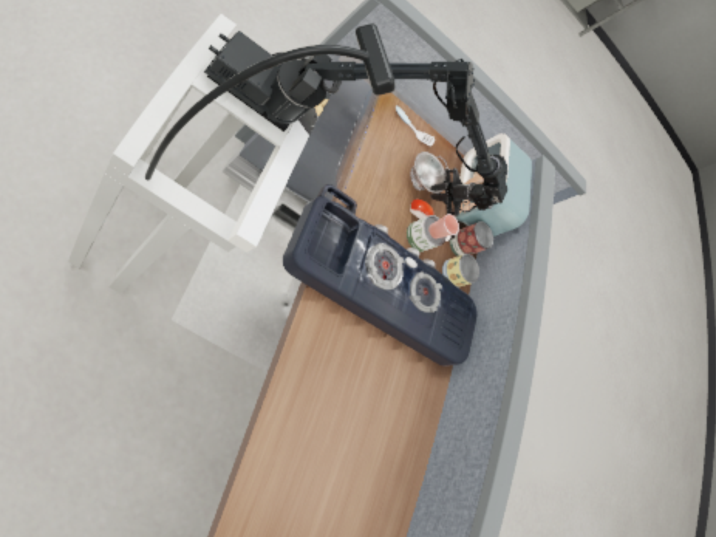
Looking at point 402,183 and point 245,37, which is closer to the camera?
point 245,37

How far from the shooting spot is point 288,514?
2.511ft

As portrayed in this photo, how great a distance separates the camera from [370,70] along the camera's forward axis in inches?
22.02

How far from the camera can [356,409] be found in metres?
0.892

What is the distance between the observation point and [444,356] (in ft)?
3.256

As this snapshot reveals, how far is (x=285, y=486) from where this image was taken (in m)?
0.775

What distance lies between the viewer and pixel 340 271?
906mm

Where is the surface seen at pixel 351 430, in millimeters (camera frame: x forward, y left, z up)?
(876, 9, -288)

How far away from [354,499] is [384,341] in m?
0.301

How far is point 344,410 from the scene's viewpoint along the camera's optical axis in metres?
0.876

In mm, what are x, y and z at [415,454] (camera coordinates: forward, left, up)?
(948, -113, -361)

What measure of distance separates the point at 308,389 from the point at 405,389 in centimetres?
21.9

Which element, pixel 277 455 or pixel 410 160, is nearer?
pixel 277 455

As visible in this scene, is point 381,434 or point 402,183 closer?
point 381,434

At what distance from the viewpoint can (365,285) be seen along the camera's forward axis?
91.4cm

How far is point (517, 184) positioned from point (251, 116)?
595 millimetres

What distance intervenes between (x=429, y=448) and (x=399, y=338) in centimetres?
23.4
